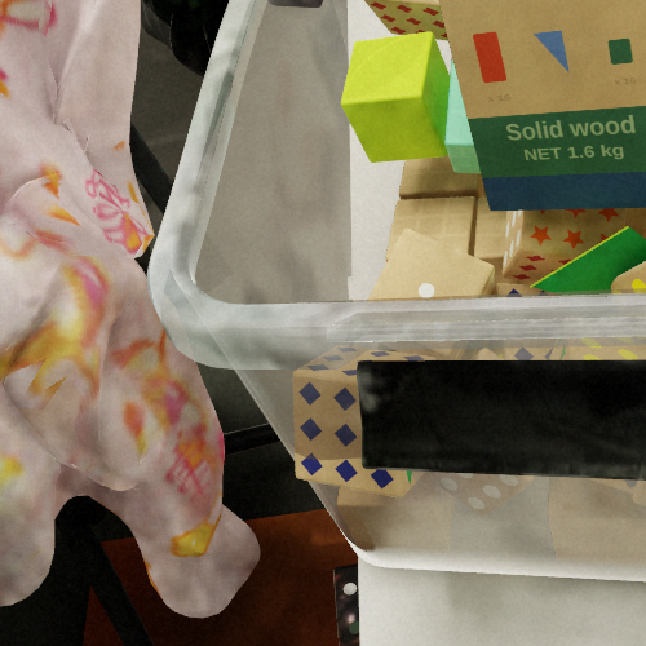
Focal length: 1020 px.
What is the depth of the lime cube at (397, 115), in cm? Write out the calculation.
True span ≈ 7.6 cm
Endpoints: (390, 36), (401, 160)
Span in the image = sqrt((401 - 390)^2 + (160 - 36)^2) = 124 px
Distance = focal length * true span / span in the image = 1020 * 7.6 / 124 = 62.5 cm
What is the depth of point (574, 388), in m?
0.361
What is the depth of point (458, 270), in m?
0.545
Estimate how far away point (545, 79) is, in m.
0.466
